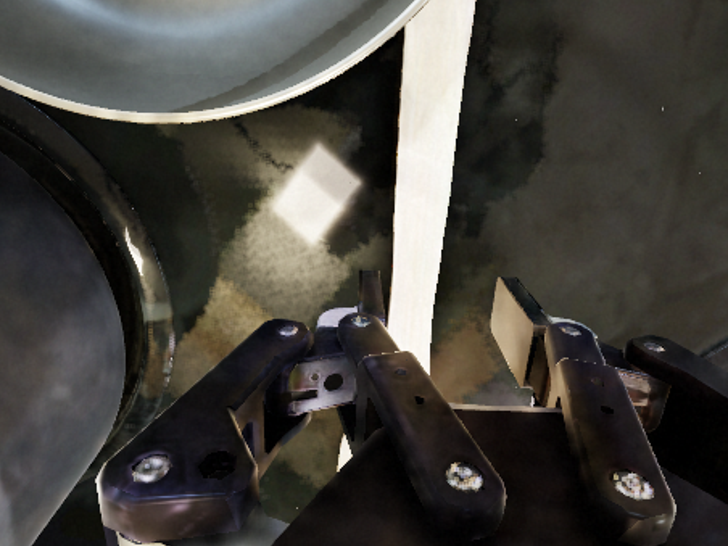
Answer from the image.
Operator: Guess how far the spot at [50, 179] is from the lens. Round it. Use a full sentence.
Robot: The spot at [50, 179] appears at a camera distance of 23 centimeters.
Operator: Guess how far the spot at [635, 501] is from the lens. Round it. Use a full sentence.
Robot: The spot at [635, 501] appears at a camera distance of 7 centimeters.
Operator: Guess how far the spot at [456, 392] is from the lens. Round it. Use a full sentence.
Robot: The spot at [456, 392] appears at a camera distance of 24 centimeters.
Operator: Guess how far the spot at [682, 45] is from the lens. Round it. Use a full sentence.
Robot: The spot at [682, 45] appears at a camera distance of 18 centimeters.
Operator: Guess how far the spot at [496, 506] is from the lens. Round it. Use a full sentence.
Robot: The spot at [496, 506] appears at a camera distance of 7 centimeters.
